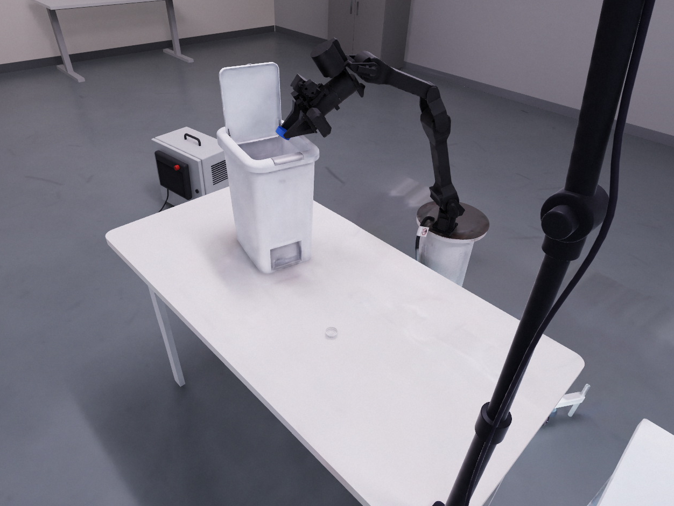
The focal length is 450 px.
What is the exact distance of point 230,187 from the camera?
124.4cm

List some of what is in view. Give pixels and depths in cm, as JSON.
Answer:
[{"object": "white trash bin", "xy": [279, 163], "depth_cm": 104.1}]

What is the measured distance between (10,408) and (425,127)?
181.7cm

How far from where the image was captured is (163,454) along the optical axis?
159.4 cm

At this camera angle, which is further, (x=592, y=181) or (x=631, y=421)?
(x=631, y=421)

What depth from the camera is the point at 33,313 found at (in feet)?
6.910

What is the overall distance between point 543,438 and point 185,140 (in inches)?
92.28

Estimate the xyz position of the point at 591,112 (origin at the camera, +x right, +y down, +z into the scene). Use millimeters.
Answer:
(177, -98, 315)

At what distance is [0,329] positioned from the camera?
202.0cm

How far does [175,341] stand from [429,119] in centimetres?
147.0

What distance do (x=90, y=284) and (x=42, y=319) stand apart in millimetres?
274

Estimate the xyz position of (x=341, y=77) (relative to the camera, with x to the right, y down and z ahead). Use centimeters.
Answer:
(1.0, -40.4, 103.5)

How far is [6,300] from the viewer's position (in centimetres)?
216.6

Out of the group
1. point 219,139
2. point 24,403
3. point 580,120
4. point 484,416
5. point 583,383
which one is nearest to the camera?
point 580,120

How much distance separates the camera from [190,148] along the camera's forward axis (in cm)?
256.3

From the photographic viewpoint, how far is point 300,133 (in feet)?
3.487

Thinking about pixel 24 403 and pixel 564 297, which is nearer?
pixel 564 297

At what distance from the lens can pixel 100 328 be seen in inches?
80.55
